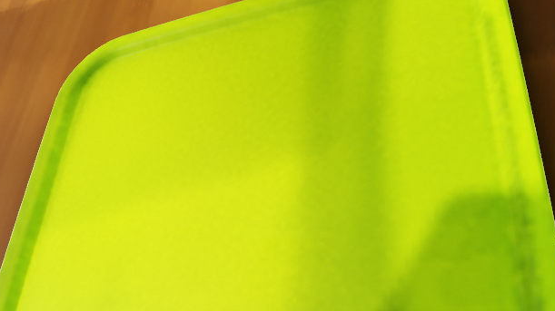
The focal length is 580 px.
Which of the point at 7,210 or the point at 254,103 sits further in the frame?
the point at 7,210

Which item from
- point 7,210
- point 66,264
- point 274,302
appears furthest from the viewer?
point 7,210

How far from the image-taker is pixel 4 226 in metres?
0.211

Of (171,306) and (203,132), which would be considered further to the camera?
(203,132)

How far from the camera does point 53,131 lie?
0.685 ft

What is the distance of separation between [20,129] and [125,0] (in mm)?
71

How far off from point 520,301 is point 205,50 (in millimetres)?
131

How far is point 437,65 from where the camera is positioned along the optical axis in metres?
0.162

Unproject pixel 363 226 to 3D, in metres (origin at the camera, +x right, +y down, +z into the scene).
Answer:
(0.022, 0.018, 0.145)

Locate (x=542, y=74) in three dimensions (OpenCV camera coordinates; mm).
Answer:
(72, -22, 158)

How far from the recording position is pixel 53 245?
0.183 meters

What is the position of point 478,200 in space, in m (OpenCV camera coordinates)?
(0.048, 0.011, 0.137)

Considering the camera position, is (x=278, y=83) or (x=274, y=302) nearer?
(x=274, y=302)

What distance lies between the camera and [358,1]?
0.187m

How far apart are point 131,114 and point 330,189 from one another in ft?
0.274

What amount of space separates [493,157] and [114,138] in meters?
0.123

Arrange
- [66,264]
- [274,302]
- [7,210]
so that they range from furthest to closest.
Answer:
[7,210], [66,264], [274,302]

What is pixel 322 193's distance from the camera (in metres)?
0.155

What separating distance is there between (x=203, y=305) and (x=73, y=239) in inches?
2.21

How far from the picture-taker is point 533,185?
13.0 centimetres

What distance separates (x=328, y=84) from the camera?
0.570 ft

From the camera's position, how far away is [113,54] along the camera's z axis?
0.725 ft
